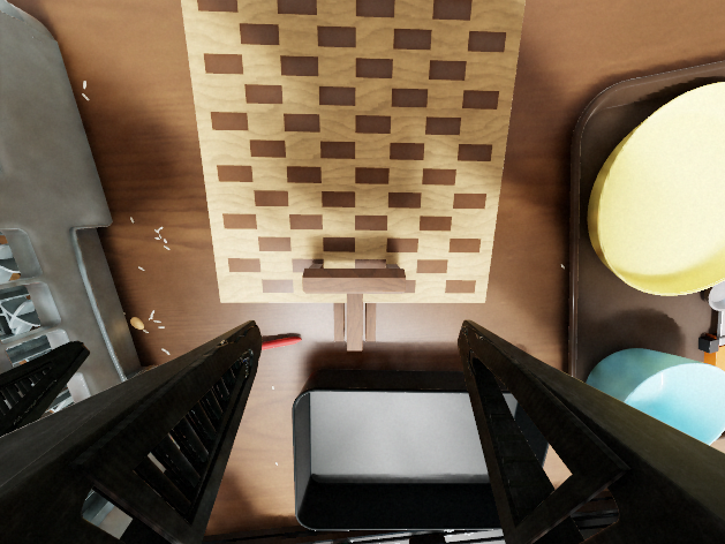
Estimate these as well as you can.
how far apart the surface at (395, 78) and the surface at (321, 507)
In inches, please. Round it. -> 17
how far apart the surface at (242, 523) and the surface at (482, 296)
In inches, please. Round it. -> 17
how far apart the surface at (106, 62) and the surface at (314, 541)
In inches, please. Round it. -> 22
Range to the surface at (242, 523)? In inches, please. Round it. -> 13
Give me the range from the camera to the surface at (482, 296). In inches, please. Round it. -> 7
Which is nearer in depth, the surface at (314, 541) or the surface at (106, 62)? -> surface at (106, 62)
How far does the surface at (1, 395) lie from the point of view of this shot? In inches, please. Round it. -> 5
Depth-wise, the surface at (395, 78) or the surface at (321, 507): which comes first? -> surface at (395, 78)
